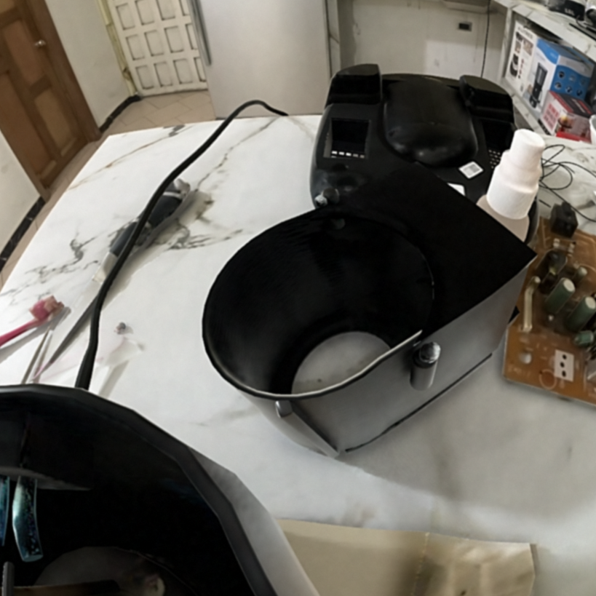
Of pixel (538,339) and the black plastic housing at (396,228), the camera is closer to the black plastic housing at (396,228).
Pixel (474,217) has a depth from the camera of 0.125 m.
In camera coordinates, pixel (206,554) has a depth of 0.144 m.
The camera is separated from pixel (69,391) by 0.053 m.
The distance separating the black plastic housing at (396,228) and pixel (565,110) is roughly 1.536 m.
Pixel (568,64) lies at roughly 1.011 m from the camera.
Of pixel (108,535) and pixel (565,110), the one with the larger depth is pixel (565,110).
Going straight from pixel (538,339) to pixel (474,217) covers 0.131 m.
